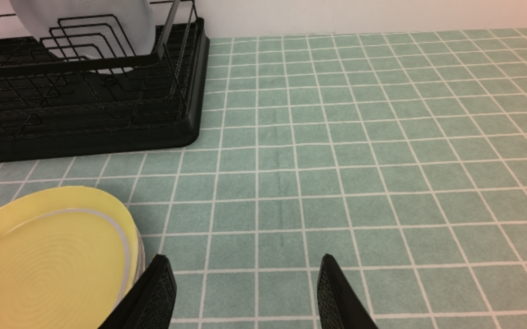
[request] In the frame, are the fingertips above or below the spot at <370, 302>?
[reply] Above.
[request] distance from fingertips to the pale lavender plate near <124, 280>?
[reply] 184 mm.
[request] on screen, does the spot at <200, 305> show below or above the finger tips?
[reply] Below.
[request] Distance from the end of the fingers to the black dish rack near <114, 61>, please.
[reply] 253 mm.
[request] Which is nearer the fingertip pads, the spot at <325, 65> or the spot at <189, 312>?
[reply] The spot at <189, 312>.
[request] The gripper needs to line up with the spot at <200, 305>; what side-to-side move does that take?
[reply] Left by 48 mm.
